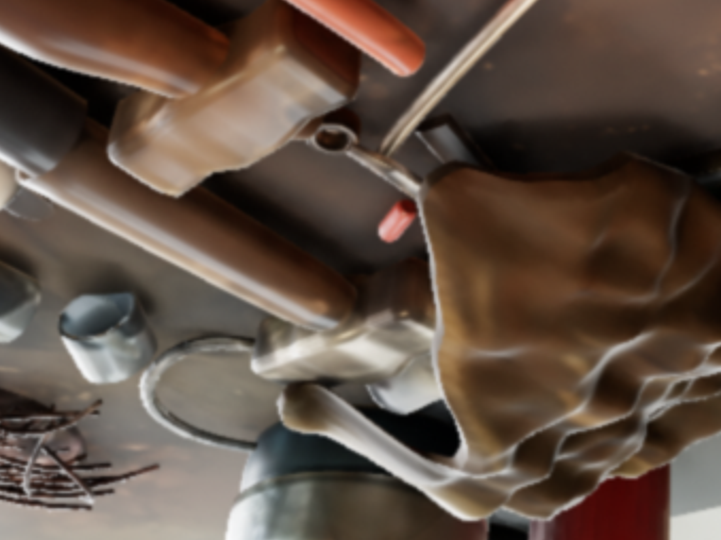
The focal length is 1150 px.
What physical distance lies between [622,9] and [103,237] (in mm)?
206

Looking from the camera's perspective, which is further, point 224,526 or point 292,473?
point 224,526

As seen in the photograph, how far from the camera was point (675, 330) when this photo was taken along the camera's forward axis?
1.083 ft

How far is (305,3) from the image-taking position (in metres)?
0.28

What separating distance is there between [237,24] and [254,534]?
24.8cm

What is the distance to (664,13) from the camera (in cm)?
29.4

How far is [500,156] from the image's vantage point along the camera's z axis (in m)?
0.35

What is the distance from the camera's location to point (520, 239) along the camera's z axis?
317mm

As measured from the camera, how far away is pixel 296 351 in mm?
417

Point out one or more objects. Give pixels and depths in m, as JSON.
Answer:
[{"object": "brown cloth rag", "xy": [658, 330], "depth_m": 0.331}, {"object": "short metal cylinder", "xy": [111, 347], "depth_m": 0.432}]

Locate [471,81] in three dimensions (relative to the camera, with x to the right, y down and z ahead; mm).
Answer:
(32, -54, 325)

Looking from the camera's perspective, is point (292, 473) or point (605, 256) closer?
point (605, 256)

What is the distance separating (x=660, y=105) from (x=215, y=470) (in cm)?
34.1

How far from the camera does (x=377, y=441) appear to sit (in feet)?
1.33

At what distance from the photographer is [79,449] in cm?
57.0

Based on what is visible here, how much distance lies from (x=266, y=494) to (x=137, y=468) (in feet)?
0.41

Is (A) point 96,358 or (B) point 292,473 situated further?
(B) point 292,473

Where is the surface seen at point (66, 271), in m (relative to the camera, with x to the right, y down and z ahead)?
(-0.106, 0.000, 0.437)
